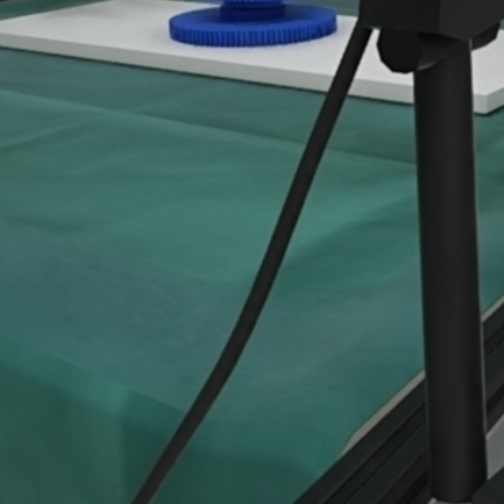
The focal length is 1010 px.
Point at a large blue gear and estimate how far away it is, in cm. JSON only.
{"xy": [198, 32], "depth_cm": 84.6}
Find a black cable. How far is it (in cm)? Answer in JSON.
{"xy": [240, 341], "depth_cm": 28.6}
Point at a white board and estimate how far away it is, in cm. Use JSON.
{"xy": [122, 32], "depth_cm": 92.5}
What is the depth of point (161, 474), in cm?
30.5
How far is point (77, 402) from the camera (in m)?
0.364
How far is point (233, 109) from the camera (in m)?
0.709
